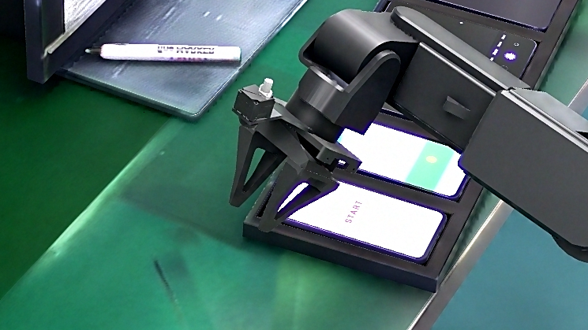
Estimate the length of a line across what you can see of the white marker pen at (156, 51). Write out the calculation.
True size: about 15.9 cm
Edge pixels: (85, 50), (241, 54)
Size in the image = sqrt((241 - 85)^2 + (54 - 50)^2) = 156 px
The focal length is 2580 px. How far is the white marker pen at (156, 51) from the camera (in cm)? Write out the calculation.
Distance = focal length * true size / size in the image = 2580 * 15.9 / 156 = 263.0 cm
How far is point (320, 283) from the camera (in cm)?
242.0
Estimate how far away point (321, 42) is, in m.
2.308
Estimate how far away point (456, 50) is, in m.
2.312
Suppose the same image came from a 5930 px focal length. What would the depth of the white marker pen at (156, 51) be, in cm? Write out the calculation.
Distance = focal length * true size / size in the image = 5930 * 15.9 / 156 = 604.4 cm
